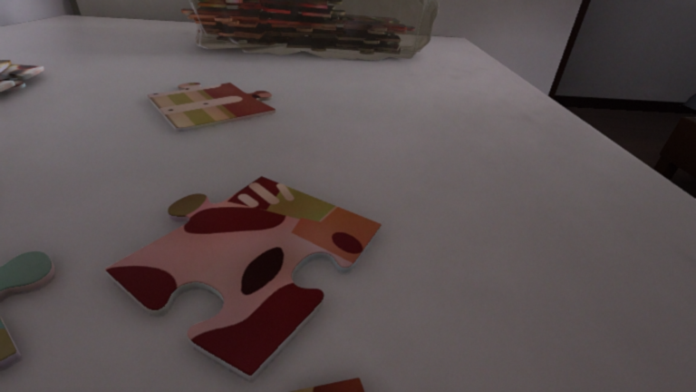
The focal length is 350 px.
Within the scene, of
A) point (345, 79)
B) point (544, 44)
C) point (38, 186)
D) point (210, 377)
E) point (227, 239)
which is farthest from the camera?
point (544, 44)

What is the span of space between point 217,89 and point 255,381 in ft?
0.554

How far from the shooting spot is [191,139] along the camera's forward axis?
0.480 ft

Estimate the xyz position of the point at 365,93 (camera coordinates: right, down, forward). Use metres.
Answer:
(0.011, -0.061, 0.209)

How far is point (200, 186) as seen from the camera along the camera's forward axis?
11.7 cm

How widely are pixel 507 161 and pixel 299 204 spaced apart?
0.296ft

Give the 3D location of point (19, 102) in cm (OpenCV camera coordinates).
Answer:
(-16.0, -4.6, 17.1)

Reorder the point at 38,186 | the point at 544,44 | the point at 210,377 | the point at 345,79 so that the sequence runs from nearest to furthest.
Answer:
the point at 210,377 → the point at 38,186 → the point at 345,79 → the point at 544,44

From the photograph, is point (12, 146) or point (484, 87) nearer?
point (12, 146)

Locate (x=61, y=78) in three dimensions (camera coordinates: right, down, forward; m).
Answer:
(-0.168, -0.069, 0.205)

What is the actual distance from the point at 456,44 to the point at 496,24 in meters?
0.073

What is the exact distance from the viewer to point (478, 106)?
199 millimetres

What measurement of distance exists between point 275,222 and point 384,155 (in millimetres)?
61

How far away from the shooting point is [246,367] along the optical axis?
0.064 metres

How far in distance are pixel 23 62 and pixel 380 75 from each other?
0.772ft

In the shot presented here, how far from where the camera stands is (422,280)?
87 millimetres

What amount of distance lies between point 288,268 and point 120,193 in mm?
66

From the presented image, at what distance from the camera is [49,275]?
0.263ft

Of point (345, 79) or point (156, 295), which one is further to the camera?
point (345, 79)

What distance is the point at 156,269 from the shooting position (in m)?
0.082

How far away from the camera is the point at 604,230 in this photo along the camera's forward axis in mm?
108

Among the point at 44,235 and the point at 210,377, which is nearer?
the point at 210,377

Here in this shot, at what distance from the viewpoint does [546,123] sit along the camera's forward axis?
18.2cm
